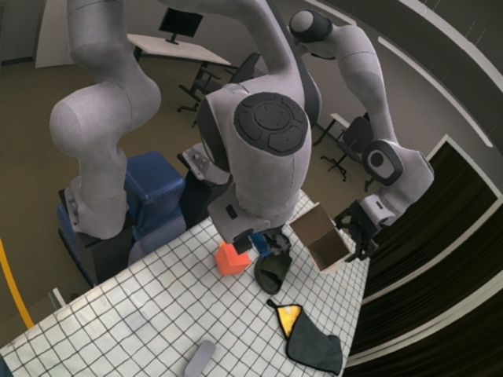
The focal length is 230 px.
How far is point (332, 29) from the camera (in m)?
0.457
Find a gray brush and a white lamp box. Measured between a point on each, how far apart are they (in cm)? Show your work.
Gray brush: pixel (207, 352), depth ≈ 41.5 cm
White lamp box: pixel (323, 231), depth ≈ 57.1 cm
Offset in the image plane ≈ 38.7 cm
Depth offset = 57.1 − 41.5 = 15.6 cm
Distance = √(offset in the image plane² + depth offset²) = √(38.7² + 15.6²) = 41.7 cm
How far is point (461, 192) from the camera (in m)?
0.837
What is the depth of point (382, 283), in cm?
112.1
